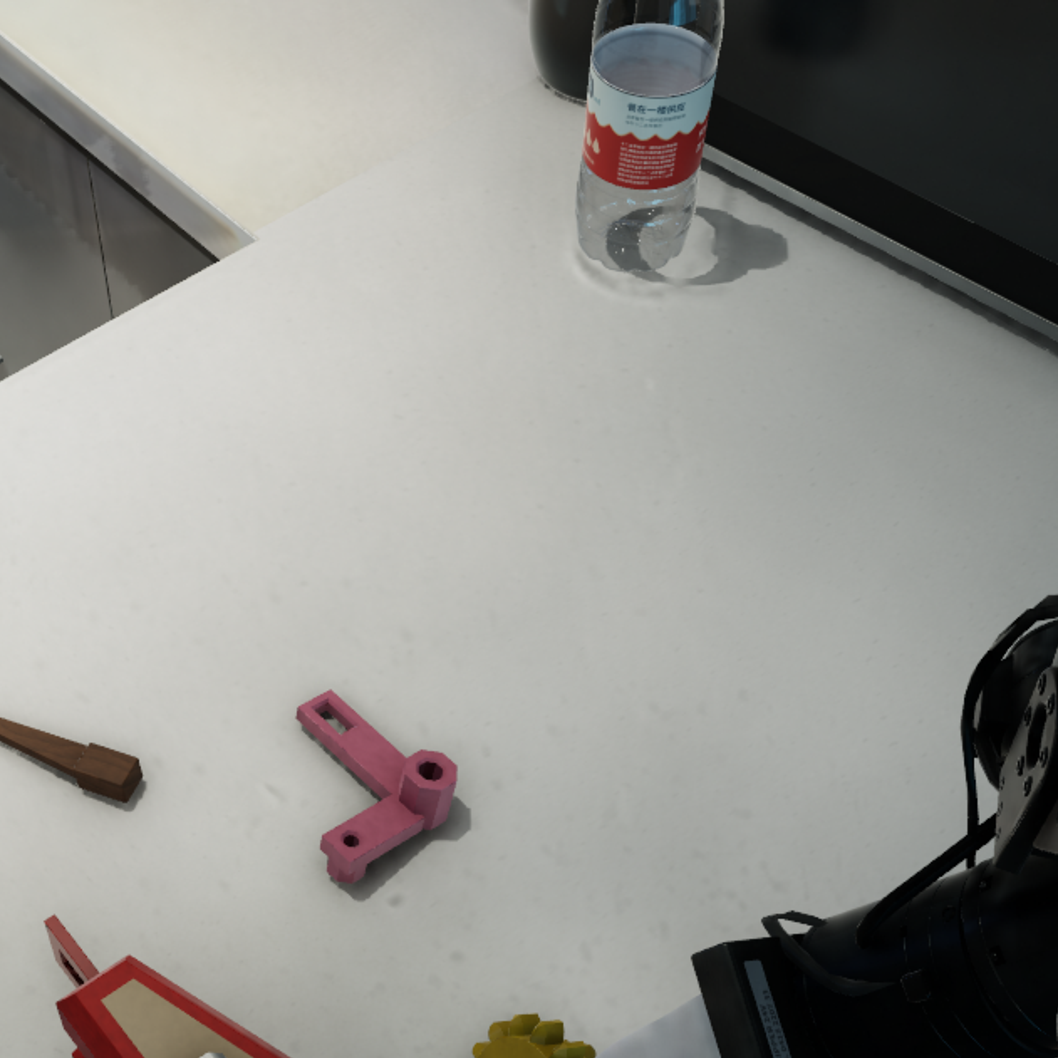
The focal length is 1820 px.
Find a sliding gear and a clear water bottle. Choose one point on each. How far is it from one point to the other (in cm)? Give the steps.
Sliding gear: pixel (518, 1057), depth: about 66.3 cm
Clear water bottle: pixel (646, 133), depth: about 91.7 cm
Difference in the image plane: about 41.9 cm
Depth difference = 91.7 - 66.3 = 25.4 cm
Straight-line distance = sqrt(difference in the image plane^2 + depth difference^2) = sqrt(41.9^2 + 25.4^2) = 49.0 cm
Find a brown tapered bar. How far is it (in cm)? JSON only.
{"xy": [113, 777], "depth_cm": 78.5}
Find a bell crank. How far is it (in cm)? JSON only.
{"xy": [414, 778], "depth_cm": 76.0}
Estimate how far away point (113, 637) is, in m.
0.852
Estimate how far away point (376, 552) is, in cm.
87.8
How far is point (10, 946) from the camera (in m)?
0.753
